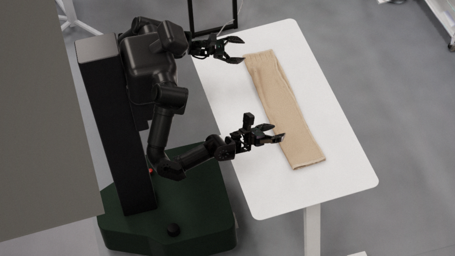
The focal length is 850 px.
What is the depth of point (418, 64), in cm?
541.2
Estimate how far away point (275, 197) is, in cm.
383.9
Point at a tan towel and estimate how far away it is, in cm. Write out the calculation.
Position in the image: (284, 114)
Endpoints: (266, 116), (296, 101)
Size in pixels = sqrt((296 - 266)^2 + (116 - 101)^2) = 34 px
Actual size ≈ 17.2 cm
Depth = focal length * actual size / size in pixels = 850 * 17.2 / 34 = 430.0 cm
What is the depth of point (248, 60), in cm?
438.8
